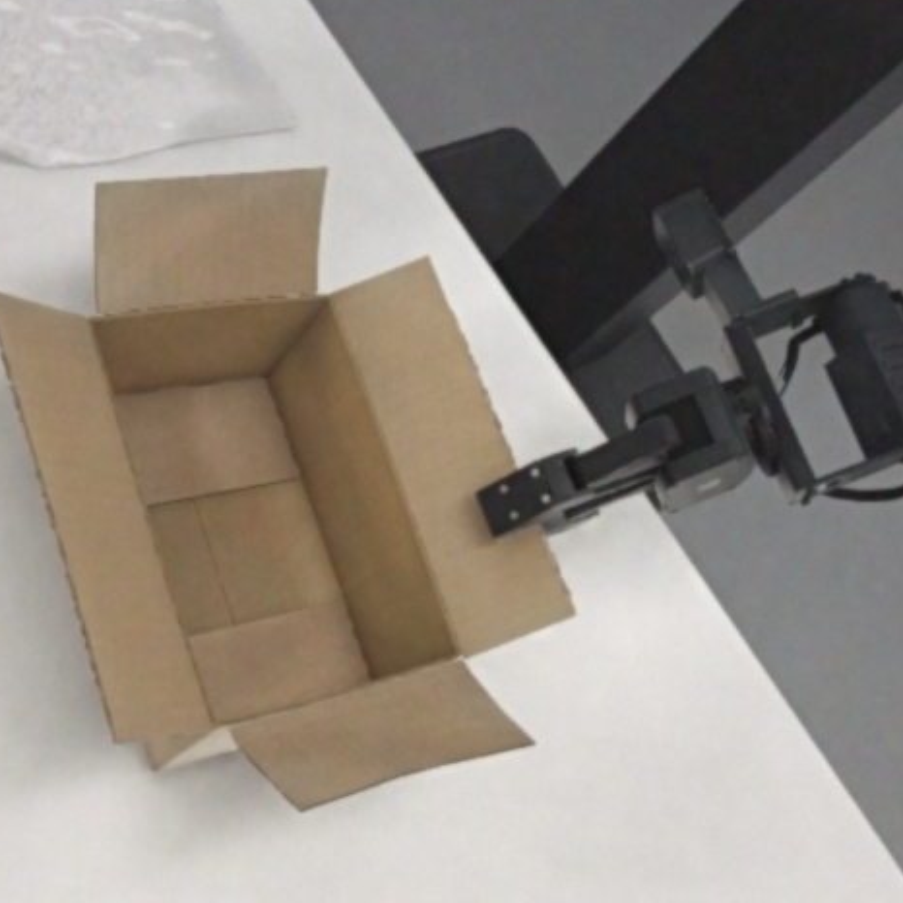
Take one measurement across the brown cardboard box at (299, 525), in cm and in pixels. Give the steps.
Physical size ≈ 31.6 cm
Endpoints: (198, 176), (376, 786)
Size in the image = √((376 - 198)² + (786 - 176)²) = 635 px
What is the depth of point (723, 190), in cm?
139.9
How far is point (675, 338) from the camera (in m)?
2.251
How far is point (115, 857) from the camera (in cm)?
69.1
